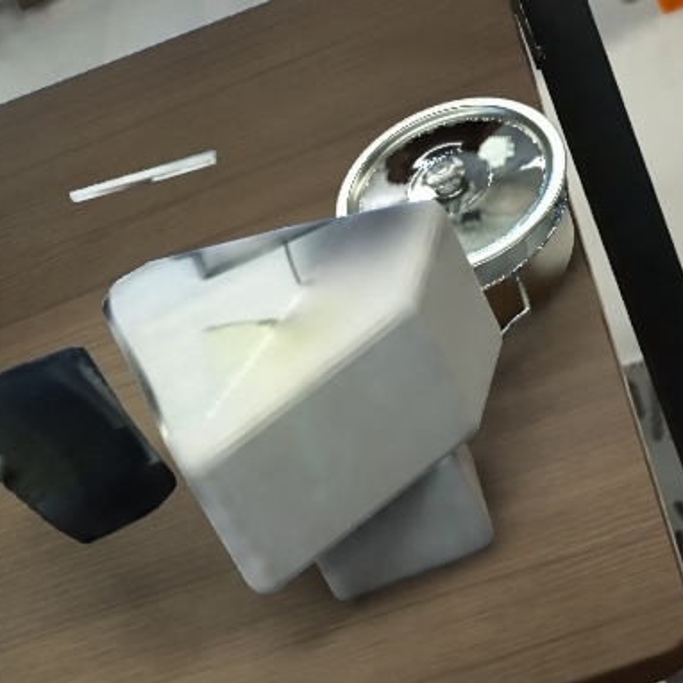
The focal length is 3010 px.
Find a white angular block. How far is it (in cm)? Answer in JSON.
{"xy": [276, 376], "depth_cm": 105.8}
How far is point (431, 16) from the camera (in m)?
1.364
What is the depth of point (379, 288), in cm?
106.7
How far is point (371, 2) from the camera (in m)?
1.388
